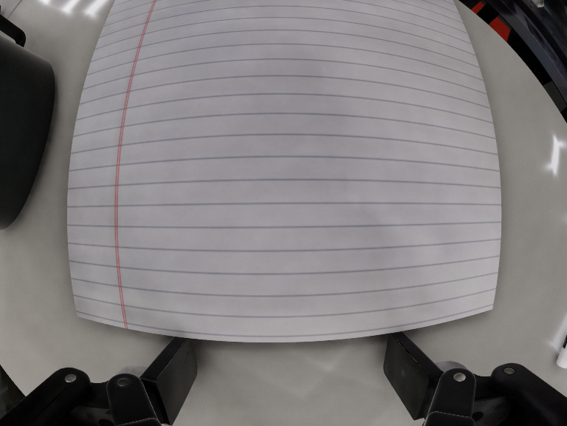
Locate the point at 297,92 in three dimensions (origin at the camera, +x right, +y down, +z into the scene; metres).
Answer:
(0.006, -0.048, 0.092)

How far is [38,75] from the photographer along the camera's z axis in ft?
0.255

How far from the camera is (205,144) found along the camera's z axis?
0.091 meters

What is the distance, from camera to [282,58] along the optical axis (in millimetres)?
92

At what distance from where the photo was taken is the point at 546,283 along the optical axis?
101mm

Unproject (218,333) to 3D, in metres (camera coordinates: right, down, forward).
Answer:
(-0.026, 0.048, 0.090)

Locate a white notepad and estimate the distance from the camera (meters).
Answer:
(223, 166), 0.091 meters

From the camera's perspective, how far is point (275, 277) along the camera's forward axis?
9.1cm

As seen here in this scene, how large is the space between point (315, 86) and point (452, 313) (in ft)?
0.387

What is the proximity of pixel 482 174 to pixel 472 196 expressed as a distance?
14mm

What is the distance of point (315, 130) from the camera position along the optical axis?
0.301 feet

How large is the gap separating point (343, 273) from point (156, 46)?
131 mm

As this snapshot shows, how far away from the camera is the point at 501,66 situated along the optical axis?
0.327ft

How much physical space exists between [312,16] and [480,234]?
12.9 cm

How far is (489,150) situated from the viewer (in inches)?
3.68
